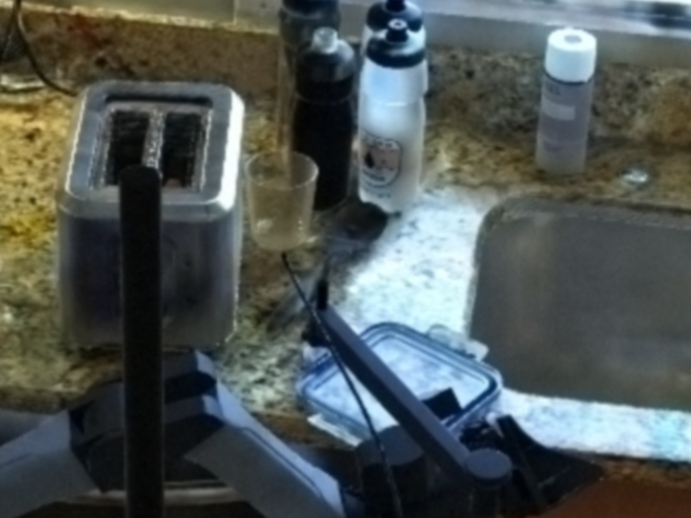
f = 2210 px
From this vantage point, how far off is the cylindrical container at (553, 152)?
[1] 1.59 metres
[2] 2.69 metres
[2] 2.69 metres
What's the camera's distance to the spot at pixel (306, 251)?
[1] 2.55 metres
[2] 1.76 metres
[1] 2.55 metres
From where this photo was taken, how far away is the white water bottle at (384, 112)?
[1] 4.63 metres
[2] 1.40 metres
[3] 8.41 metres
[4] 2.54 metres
[4] 2.54 metres
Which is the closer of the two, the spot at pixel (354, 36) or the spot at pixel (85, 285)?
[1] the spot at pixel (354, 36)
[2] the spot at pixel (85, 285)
[2] the spot at pixel (85, 285)
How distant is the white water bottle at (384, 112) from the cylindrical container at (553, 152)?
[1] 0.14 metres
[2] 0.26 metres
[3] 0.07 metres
[2] 0.26 metres
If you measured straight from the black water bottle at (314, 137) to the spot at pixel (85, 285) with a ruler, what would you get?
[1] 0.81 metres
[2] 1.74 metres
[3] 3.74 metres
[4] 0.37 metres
[4] 0.37 metres
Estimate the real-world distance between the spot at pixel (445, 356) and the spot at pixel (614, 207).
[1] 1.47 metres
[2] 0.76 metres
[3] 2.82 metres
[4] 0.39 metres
[4] 0.39 metres
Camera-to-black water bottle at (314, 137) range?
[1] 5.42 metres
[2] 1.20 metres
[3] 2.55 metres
[3] 2.55 metres
